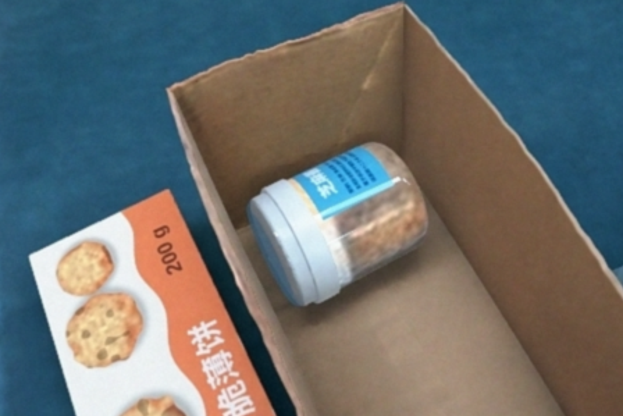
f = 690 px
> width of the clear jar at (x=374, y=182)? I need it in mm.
62 millimetres
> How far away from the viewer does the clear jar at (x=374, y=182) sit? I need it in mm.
387 millimetres
